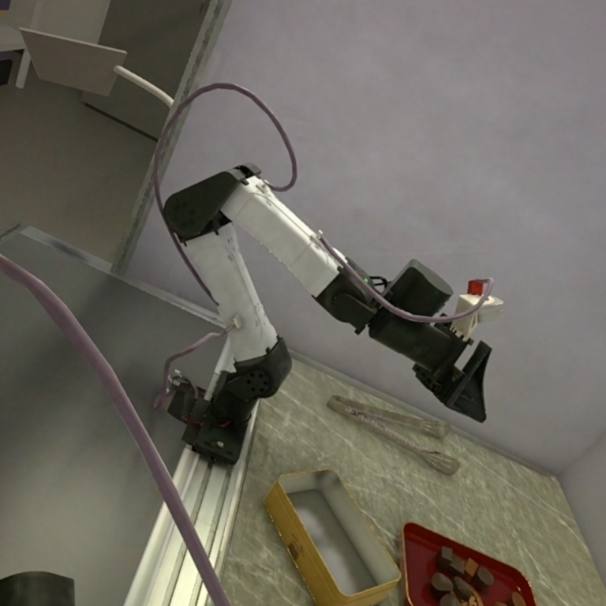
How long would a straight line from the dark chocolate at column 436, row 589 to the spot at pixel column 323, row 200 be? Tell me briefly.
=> roughly 66.2 cm
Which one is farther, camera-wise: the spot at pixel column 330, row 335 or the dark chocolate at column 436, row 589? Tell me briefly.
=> The spot at pixel column 330, row 335 lies farther out.
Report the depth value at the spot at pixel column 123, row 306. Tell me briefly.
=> The depth is 109.4 cm.
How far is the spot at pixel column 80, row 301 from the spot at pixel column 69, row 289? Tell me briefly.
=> Around 3.6 cm, point to point.
